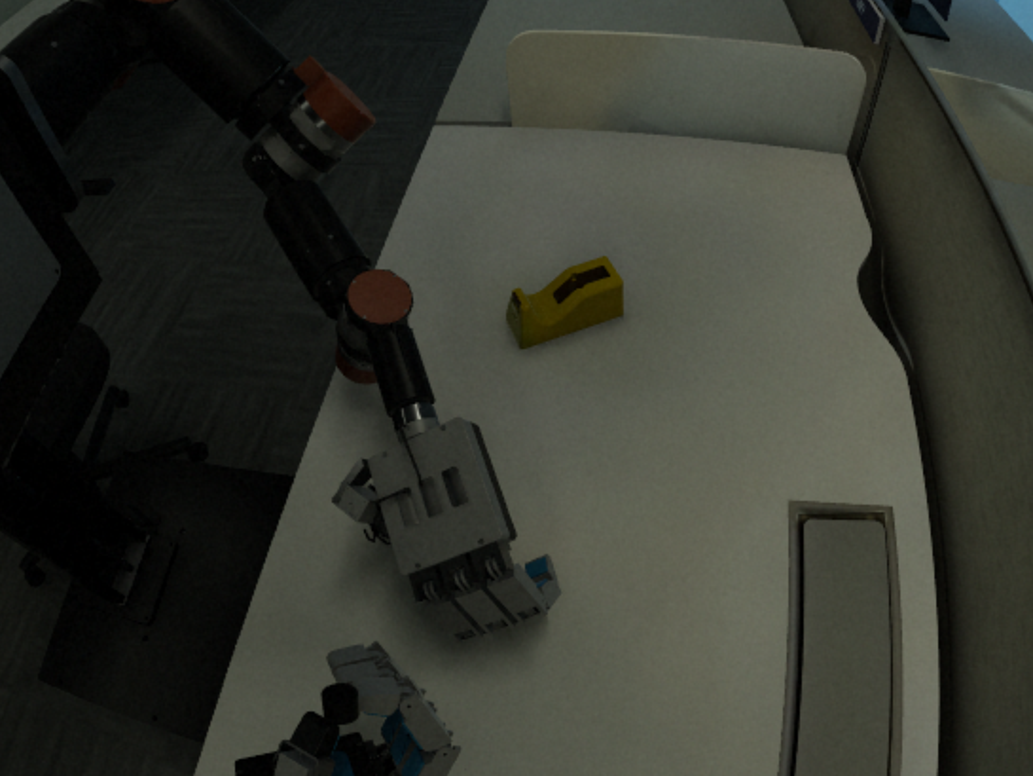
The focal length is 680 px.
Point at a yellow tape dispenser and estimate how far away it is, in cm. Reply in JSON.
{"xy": [596, 283], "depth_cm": 83.9}
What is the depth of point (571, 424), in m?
0.795
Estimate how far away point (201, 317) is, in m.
2.057
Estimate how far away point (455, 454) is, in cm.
57.3
